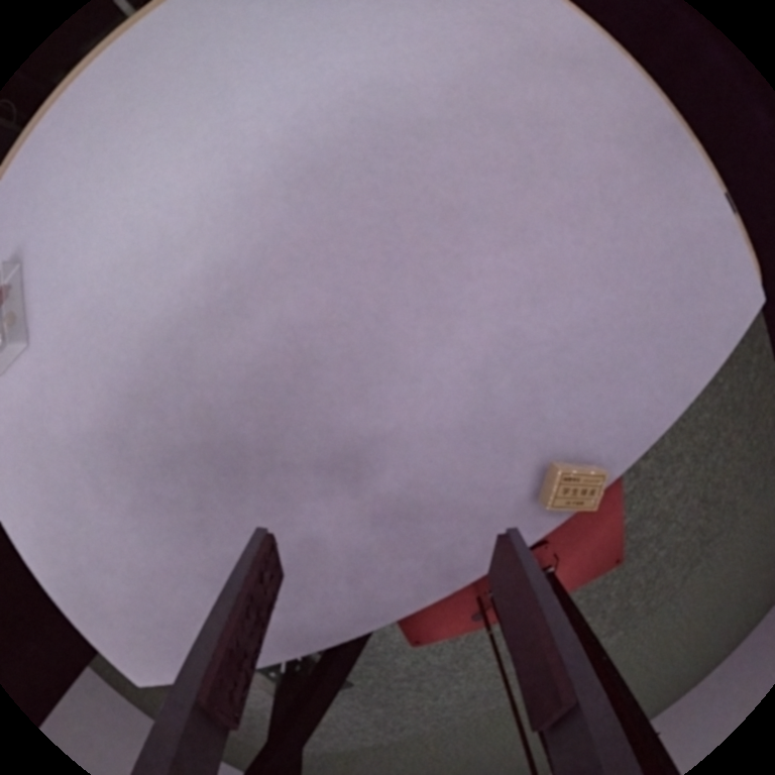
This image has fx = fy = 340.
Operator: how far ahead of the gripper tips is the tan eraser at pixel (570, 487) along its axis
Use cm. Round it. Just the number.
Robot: 5
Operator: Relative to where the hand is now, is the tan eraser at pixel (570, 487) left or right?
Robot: right
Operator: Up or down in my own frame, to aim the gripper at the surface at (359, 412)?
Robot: up
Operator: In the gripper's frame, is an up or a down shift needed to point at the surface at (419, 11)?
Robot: up
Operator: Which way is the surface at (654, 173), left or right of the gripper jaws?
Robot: right
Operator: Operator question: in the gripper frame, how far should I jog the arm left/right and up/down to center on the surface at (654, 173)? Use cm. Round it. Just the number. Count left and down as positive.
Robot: [-16, -16]
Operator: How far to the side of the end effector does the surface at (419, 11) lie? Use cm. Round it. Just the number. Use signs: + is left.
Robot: -2
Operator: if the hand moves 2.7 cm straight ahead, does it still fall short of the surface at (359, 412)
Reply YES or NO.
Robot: YES.
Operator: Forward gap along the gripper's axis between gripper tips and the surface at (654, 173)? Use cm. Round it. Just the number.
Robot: 9
